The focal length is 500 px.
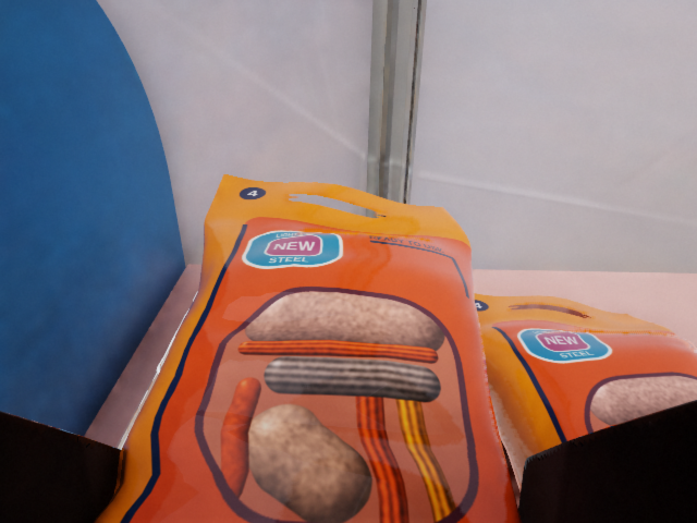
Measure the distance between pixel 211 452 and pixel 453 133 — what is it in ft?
1.126

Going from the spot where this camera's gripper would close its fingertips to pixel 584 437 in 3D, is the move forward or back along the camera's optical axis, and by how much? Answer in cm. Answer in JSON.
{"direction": "back", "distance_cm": 1.8}

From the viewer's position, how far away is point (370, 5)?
1.115ft

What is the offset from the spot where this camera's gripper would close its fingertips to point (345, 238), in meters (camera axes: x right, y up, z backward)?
(0.003, 0.035, -0.043)

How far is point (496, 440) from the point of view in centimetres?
7.9

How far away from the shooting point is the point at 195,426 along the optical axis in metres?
0.076

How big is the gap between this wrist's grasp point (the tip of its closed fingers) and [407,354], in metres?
0.020

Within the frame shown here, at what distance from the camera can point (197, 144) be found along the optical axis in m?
0.230

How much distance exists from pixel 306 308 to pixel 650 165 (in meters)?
0.312

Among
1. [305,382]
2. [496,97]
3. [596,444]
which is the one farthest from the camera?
[496,97]

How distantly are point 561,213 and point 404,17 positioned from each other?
0.175 metres

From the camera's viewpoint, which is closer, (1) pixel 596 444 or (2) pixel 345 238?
(1) pixel 596 444

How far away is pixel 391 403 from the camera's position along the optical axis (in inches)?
3.14

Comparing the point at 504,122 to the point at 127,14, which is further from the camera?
the point at 504,122

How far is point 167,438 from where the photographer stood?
7.5 cm

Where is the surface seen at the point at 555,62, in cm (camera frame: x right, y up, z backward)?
(13.4, 12.8, -32.5)

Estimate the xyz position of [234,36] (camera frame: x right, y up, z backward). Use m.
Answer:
(-0.053, 0.104, -0.234)

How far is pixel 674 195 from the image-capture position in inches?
12.82

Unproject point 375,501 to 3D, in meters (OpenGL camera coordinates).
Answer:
(0.004, -0.032, -0.067)

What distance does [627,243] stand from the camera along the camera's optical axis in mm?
352

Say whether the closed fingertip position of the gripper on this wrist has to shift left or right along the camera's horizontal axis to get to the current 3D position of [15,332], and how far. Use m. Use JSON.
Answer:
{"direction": "left", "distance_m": 0.074}

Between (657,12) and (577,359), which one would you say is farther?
(657,12)

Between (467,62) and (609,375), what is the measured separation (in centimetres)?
27.7

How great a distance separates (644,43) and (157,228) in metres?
0.294

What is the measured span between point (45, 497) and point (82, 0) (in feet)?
0.445

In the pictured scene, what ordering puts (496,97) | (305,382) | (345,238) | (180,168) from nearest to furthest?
1. (305,382)
2. (345,238)
3. (180,168)
4. (496,97)

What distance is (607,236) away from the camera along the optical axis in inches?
14.05
